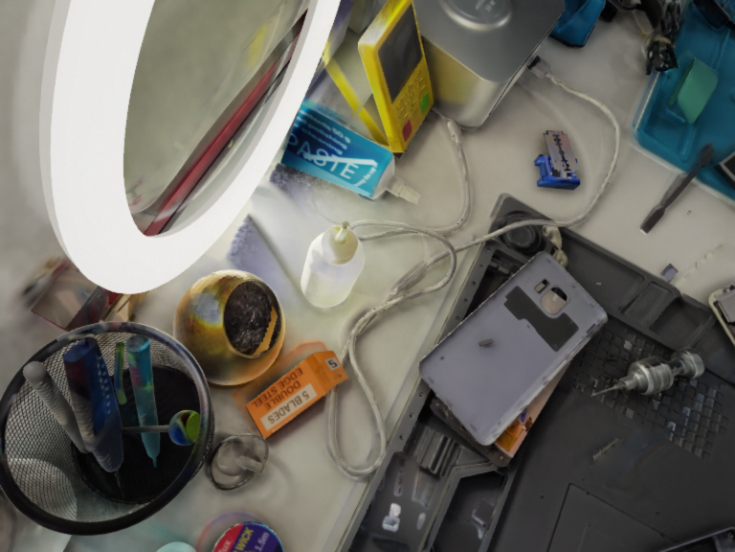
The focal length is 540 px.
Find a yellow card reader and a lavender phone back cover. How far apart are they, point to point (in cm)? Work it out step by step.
Yellow card reader: pixel (396, 100), depth ~ 38.5 cm
Lavender phone back cover: pixel (474, 373), depth ~ 37.0 cm
Gap in the image plane ~ 19.9 cm
Depth gap = 38.5 - 37.0 = 1.5 cm
Distance = sqrt(gap in the image plane**2 + depth gap**2) = sqrt(19.9**2 + 1.5**2) = 20.0 cm
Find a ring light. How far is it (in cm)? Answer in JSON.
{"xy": [101, 41], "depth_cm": 15.3}
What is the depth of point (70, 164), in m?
0.170
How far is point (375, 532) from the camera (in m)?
0.338
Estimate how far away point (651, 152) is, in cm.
48.0
